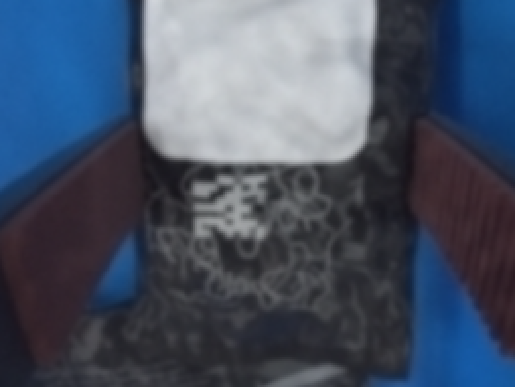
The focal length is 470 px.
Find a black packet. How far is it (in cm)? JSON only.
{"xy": [223, 60], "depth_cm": 9.3}
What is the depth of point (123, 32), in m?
0.119
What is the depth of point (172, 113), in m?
0.099
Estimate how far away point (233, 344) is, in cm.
13.3
